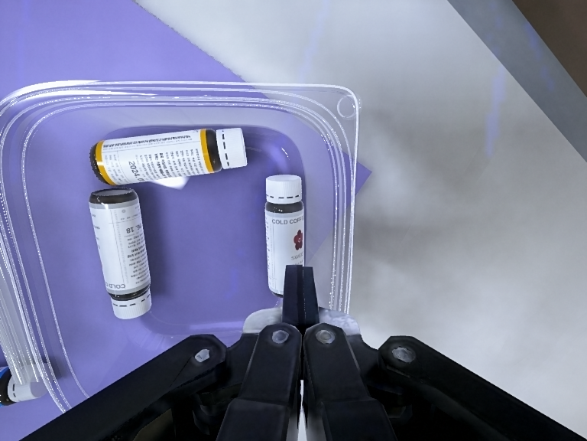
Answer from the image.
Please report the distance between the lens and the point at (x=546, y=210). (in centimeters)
Around 22.8 cm.
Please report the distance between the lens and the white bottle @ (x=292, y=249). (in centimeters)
Around 17.6 cm.
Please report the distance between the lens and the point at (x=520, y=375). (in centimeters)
Around 28.8 cm.
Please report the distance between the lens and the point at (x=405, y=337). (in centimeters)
Around 7.6 cm.
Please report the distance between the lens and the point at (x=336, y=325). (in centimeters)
Around 8.8 cm.
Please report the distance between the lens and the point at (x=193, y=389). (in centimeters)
Around 6.4 cm.
